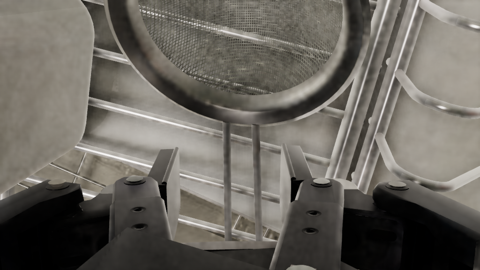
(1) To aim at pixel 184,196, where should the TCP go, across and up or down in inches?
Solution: left 1.8, then down 4.3
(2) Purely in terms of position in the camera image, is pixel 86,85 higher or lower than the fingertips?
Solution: higher
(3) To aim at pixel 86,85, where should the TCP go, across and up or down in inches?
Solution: left 2.1, then up 1.2
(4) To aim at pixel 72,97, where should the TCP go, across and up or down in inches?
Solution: left 2.2, then up 1.0
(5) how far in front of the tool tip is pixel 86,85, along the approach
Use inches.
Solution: 0.6
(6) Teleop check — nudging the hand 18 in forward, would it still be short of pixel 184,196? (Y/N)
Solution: N
